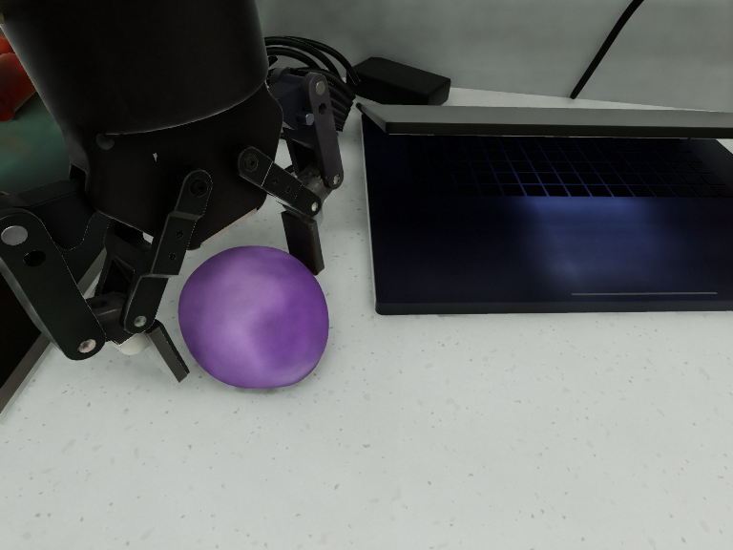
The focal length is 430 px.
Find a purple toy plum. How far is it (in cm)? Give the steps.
Pixel: (268, 336)
Edges: (178, 317), (328, 317)
Apparent span = 328 - 178 = 150 px
Actual span ≈ 7.6 cm
Distance from the camera = focal length · actual span / apparent span = 430 · 7.6 / 150 = 21.8 cm
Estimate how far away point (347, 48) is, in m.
0.512
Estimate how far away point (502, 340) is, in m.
0.276
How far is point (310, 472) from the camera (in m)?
0.216
